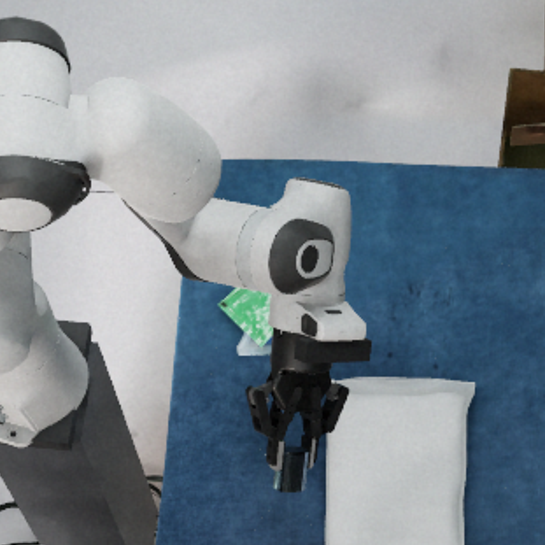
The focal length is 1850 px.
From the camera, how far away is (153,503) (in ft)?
10.016

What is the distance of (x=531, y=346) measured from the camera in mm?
2428

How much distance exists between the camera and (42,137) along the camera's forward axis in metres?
1.784

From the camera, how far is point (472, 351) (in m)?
2.429

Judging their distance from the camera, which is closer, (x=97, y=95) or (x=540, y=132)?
(x=97, y=95)

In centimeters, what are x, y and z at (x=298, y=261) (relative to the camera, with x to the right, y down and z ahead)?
(3.0, -1.2, 207.6)

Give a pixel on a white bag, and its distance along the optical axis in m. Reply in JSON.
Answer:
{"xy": [384, 495], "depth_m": 2.315}

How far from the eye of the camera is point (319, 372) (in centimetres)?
218.6

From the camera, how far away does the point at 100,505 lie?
2651 mm

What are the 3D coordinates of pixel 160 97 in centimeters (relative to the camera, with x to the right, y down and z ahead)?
(-11.1, -17.4, 185.1)

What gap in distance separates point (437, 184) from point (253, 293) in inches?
11.90

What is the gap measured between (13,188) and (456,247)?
2.906 feet

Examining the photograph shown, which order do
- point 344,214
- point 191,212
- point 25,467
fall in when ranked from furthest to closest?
point 25,467 → point 344,214 → point 191,212

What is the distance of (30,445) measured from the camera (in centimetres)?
240.3

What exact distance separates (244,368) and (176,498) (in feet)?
0.648

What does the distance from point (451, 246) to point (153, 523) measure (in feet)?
2.798

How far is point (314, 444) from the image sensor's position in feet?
7.323
